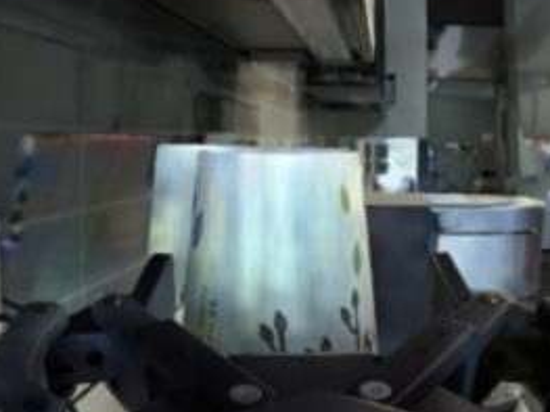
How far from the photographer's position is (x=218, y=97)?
4.400 feet

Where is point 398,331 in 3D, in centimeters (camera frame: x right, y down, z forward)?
(16.0, 16.8, 78.7)

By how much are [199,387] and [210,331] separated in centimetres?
8.8

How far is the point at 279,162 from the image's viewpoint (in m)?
0.196

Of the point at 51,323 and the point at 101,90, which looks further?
the point at 101,90

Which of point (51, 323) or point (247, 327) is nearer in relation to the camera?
point (51, 323)

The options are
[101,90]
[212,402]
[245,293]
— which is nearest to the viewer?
[212,402]

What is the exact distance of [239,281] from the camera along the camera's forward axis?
0.200m

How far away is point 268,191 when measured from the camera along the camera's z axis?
0.644 feet

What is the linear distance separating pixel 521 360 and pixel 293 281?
0.077m

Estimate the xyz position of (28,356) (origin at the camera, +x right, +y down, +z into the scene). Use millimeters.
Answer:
(-56, 36, 130)

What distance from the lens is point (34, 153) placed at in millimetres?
630

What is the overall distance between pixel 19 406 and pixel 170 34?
38.27 inches

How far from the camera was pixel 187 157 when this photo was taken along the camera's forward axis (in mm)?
280

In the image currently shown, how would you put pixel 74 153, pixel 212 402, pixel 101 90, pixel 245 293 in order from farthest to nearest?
pixel 101 90
pixel 74 153
pixel 245 293
pixel 212 402

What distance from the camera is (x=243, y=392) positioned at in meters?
0.116

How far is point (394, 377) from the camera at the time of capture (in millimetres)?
119

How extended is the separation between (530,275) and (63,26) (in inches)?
26.53

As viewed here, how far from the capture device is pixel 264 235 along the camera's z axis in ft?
0.646

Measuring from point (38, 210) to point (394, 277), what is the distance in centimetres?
44.3

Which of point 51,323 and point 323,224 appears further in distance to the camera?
point 323,224

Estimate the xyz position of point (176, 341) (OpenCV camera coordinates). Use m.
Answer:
(-0.022, 0.031, 0.134)

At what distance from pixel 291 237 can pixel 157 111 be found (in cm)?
83.1
